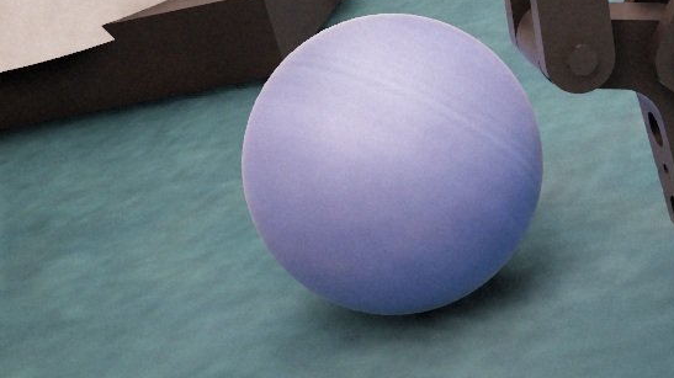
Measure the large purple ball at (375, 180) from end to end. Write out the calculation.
Real span ≈ 6.2 cm
Opposite edges: (285, 270), (498, 58)
Apparent span = √((498 - 285)² + (270 - 58)²) = 301 px
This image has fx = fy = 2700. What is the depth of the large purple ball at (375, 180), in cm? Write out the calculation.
Depth = focal length × real span / apparent span = 2700 × 6.2 / 301 = 55.6 cm
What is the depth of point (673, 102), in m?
0.455
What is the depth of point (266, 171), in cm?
55.2
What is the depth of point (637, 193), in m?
0.609
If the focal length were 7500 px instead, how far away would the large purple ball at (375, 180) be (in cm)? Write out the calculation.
Depth = focal length × real span / apparent span = 7500 × 6.2 / 301 = 154.5 cm
